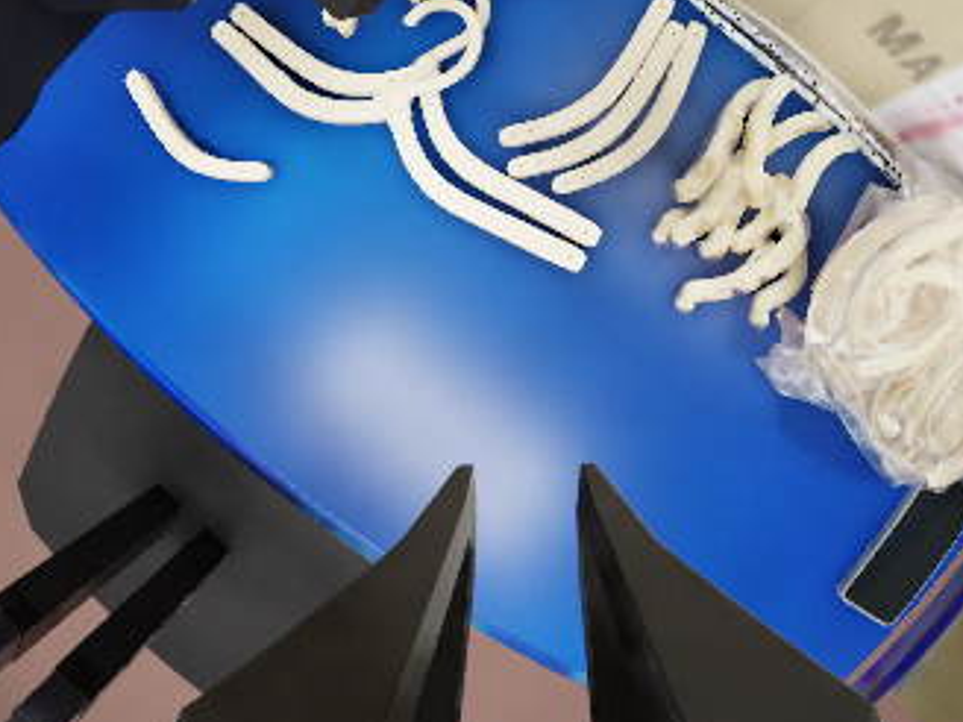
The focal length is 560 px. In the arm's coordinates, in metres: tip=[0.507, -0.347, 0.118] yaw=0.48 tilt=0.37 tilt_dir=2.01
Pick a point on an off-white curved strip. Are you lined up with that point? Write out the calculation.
Off-white curved strip: at (582, 230)
Spot straight below the gripper: (517, 340)
Offset right in the image ≈ 0.033 m
Offset up in the image ≈ 0.059 m
Image right, in the arm's axes = (cos(yaw), sin(yaw)) = (cos(0.48), sin(0.48)) = (0.887, 0.462)
Image up, in the arm's axes = (-sin(yaw), cos(yaw)) = (-0.462, 0.887)
Move = offset right × image right + offset up × image up = 0.033 × (0.887, 0.462) + 0.059 × (-0.462, 0.887) = (0.002, 0.068) m
Target = tip + move = (0.507, -0.347) + (0.002, 0.068) = (0.509, -0.279) m
Length of the move = √(0.002² + 0.068²) = 0.068 m
Lined up (within 0.02 m)? 0.068 ≥ 0.02, so no
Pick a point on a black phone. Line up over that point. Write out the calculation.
Black phone: at (891, 594)
Spot straight below the gripper: (517, 340)
Offset right in the image ≈ 0.272 m
Offset up in the image ≈ -0.191 m
Image right, in the arm's axes = (cos(yaw), sin(yaw)) = (cos(0.48), sin(0.48)) = (0.887, 0.462)
Image up, in the arm's axes = (-sin(yaw), cos(yaw)) = (-0.462, 0.887)
Move = offset right × image right + offset up × image up = 0.272 × (0.887, 0.462) + (-0.191) × (-0.462, 0.887) = (0.330, -0.044) m
Target = tip + move = (0.507, -0.347) + (0.330, -0.044) = (0.837, -0.391) m
Length of the move = √(0.330² + (-0.044)²) = 0.333 m
Already lined up (within 0.02 m)? 0.333 ≥ 0.02, so no
